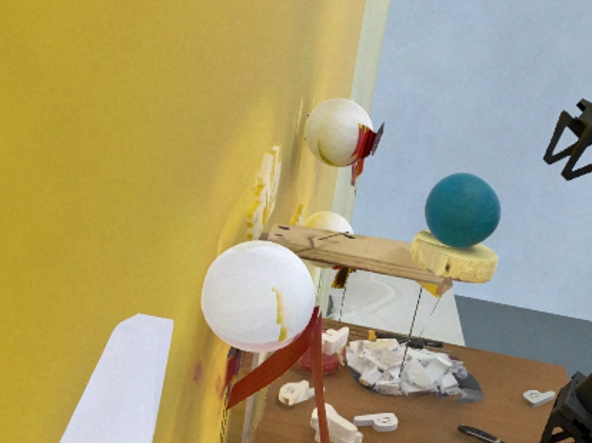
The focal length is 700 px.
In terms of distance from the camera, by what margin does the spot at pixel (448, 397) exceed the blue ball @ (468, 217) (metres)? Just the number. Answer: 0.310
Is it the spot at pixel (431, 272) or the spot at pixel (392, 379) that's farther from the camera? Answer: spot at pixel (392, 379)
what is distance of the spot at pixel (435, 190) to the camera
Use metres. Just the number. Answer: 0.754
